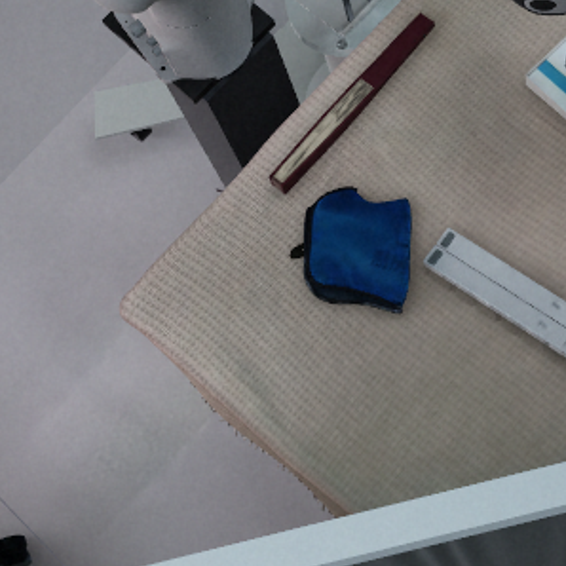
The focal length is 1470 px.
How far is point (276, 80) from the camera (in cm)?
228.3
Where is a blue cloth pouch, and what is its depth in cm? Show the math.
Position in the image: (371, 247)
Opposite edges: (344, 303), (360, 195)
Apparent size = sqrt((360 - 344)**2 + (303 - 195)**2) = 109 px
Physical size ~ 15.5 cm
Distance from the camera = focal length * physical size / apparent size = 1470 * 15.5 / 109 = 209.0 cm
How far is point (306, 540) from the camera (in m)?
0.871
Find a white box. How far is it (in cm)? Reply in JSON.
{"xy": [547, 82], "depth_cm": 203.0}
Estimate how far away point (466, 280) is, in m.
1.983
